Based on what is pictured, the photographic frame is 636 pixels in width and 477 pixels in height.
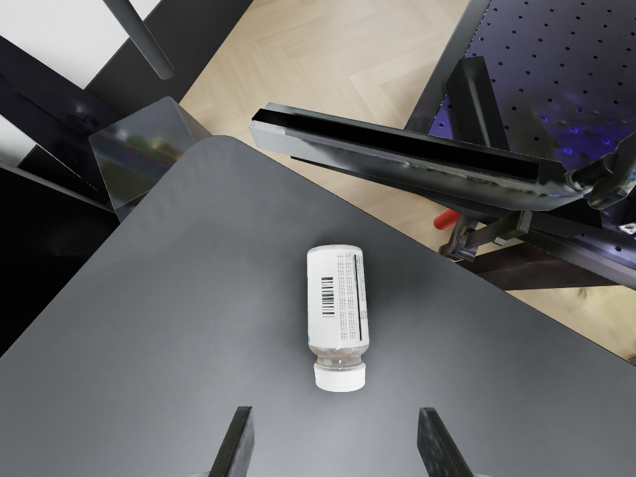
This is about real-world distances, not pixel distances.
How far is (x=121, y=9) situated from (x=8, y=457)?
37.6cm

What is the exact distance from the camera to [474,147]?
0.181 meters

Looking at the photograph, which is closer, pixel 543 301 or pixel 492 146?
pixel 492 146

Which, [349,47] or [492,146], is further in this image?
[349,47]

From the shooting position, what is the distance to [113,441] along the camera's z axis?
19.8cm

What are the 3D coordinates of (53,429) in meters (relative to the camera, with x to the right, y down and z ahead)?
(-0.231, 0.167, 0.202)

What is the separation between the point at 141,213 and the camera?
252 mm

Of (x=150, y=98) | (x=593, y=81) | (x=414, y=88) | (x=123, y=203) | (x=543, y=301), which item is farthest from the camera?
(x=414, y=88)

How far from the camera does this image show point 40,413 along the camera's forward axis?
8.08 inches

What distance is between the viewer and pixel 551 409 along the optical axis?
0.193 m

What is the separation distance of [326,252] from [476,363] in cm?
16.9

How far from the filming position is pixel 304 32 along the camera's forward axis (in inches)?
51.90

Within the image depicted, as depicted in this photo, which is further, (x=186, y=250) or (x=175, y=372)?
(x=186, y=250)

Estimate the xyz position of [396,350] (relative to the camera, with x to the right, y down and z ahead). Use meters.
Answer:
(0.071, 0.102, 0.209)

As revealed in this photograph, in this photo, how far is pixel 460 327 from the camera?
0.212 metres

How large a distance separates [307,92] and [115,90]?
83.1 cm

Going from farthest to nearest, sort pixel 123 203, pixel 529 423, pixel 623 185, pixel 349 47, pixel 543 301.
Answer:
pixel 349 47
pixel 543 301
pixel 123 203
pixel 529 423
pixel 623 185

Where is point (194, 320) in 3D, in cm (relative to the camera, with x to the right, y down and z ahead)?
(-12.0, 7.9, 22.1)

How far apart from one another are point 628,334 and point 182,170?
1526 millimetres

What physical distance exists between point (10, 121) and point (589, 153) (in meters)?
1.214

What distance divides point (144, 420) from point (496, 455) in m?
0.298

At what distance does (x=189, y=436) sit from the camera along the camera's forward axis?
19.7 cm

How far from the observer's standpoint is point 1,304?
0.539 meters
